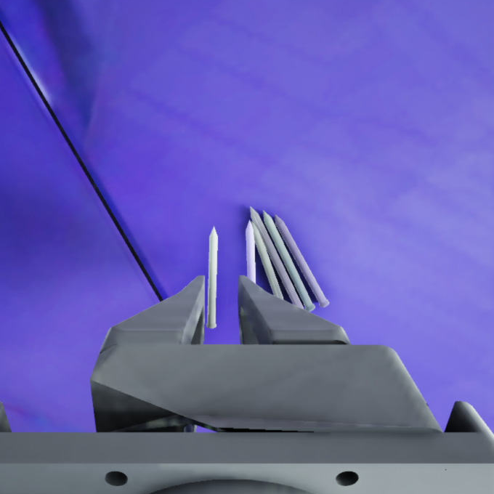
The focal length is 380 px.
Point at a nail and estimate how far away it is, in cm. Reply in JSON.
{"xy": [212, 309], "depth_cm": 18.7}
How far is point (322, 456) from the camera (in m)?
0.066
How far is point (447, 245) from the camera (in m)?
0.186
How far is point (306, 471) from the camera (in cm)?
6.6
